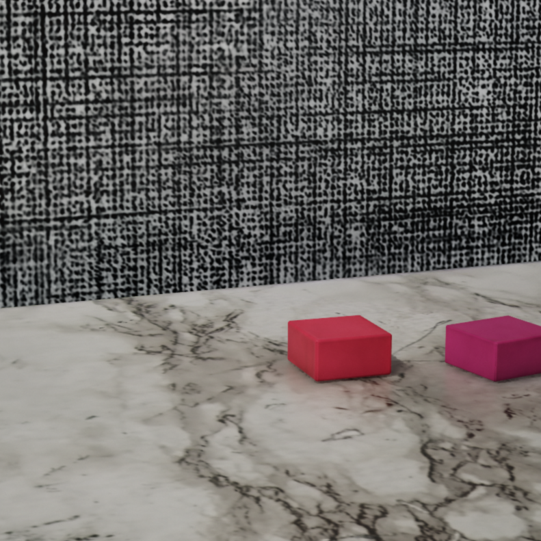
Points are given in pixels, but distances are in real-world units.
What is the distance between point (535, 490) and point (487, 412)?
0.243 ft

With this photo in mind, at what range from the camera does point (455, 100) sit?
82.0 centimetres

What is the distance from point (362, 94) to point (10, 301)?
0.20 m

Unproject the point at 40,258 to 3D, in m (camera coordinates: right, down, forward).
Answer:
(-0.109, -0.006, 0.750)

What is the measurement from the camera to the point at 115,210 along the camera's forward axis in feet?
2.49

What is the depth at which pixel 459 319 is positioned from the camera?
0.65 metres

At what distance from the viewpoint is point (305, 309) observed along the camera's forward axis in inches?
26.37

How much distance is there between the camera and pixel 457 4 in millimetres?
809

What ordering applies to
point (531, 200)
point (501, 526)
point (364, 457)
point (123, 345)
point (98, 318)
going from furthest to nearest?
point (531, 200)
point (98, 318)
point (123, 345)
point (364, 457)
point (501, 526)

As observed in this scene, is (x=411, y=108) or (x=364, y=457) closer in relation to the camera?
(x=364, y=457)

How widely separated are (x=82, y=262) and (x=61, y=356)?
167mm

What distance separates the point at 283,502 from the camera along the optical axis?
0.45 m

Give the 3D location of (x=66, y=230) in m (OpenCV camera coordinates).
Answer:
(-0.097, -0.019, 0.753)

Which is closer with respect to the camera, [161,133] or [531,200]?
[161,133]

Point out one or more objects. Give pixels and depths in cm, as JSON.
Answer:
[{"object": "pinkish-red block", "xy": [348, 347], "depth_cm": 56.3}, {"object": "magenta block", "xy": [516, 355], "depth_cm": 56.5}]

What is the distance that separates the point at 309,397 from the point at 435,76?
0.31 m

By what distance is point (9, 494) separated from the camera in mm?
453

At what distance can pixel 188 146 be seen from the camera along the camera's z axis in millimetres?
768
